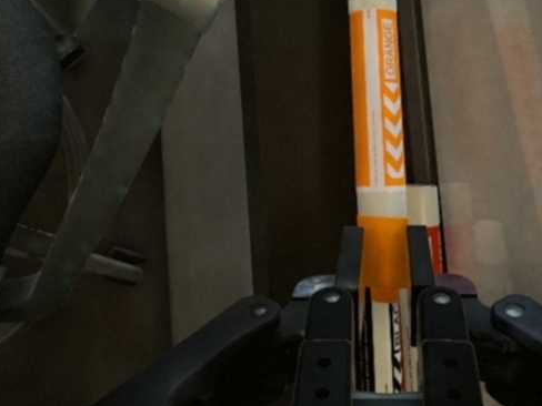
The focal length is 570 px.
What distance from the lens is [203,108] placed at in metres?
0.712

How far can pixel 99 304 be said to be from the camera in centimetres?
107.0

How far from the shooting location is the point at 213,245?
696 millimetres

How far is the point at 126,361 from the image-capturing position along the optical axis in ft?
3.534

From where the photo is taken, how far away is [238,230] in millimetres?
578

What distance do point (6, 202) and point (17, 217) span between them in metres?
0.015

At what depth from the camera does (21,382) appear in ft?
3.391

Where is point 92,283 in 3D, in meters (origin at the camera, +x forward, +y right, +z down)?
(1.069, -0.290, 0.133)

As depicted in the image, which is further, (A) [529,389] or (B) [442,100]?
(B) [442,100]

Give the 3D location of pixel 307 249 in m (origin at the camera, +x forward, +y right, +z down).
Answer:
(0.234, 0.016, 0.018)

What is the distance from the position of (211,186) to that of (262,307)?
543mm

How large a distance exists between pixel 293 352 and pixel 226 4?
1.611ft

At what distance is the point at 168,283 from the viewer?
43.42 inches

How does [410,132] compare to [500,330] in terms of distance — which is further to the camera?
[410,132]

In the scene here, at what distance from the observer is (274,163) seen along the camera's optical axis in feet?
0.759

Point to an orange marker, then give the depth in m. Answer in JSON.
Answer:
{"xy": [378, 31], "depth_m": 0.201}

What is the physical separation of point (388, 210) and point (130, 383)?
97 mm
